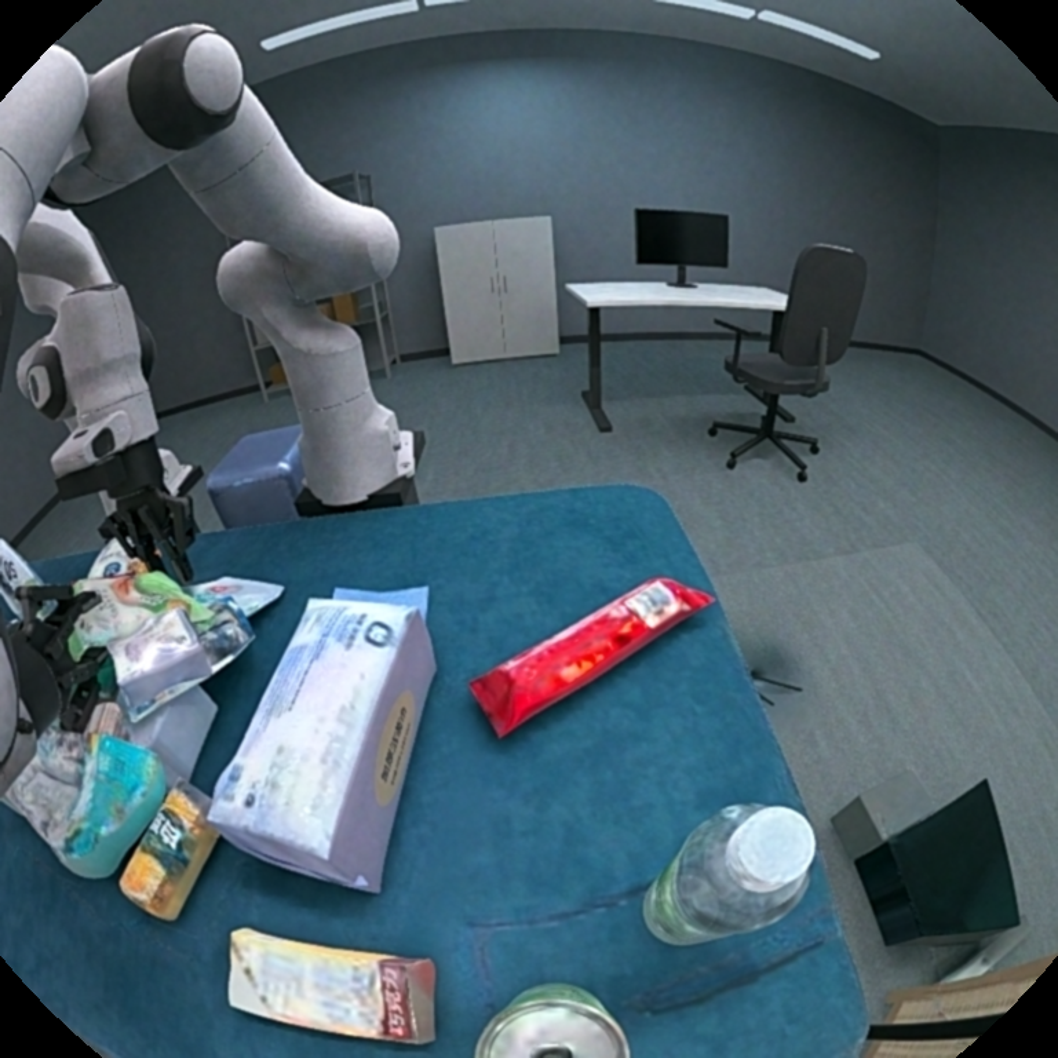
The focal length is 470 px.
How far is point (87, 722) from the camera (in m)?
0.252
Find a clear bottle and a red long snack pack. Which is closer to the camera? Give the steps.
Clear bottle: pixel (711, 893), depth ≈ 12.9 cm
Red long snack pack: pixel (513, 699), depth ≈ 33.9 cm
Depths: 12.9 < 33.9
Closer: clear bottle
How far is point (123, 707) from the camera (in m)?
0.285
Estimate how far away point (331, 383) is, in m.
0.540
